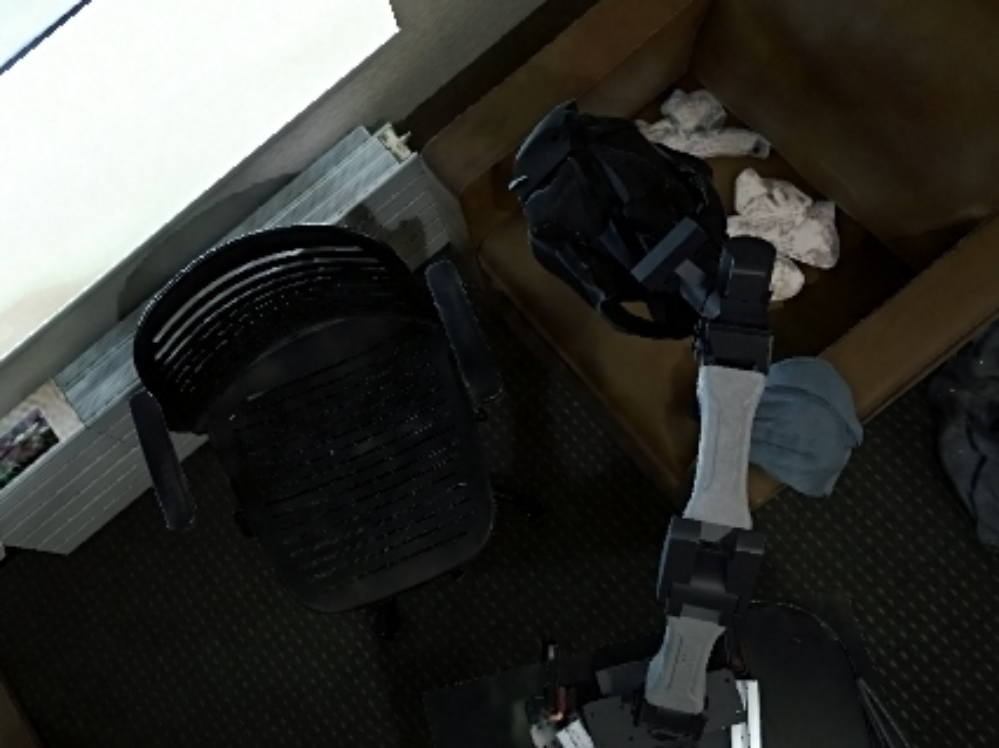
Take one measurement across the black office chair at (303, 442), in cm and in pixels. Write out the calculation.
Physical span ≈ 57.8 cm
Edges: (156, 492), (500, 377)
Span in the image = √((500 − 156)² + (492 − 377)²) = 363 px
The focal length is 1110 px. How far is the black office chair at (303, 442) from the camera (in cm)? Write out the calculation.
Depth = focal length × physical span / span in the image = 1110 × 57.8 / 363 = 176.7 cm
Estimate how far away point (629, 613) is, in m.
2.244
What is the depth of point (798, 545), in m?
2.208
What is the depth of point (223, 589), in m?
2.440
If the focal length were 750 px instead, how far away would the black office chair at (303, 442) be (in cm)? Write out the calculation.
Depth = focal length × physical span / span in the image = 750 × 57.8 / 363 = 119.4 cm
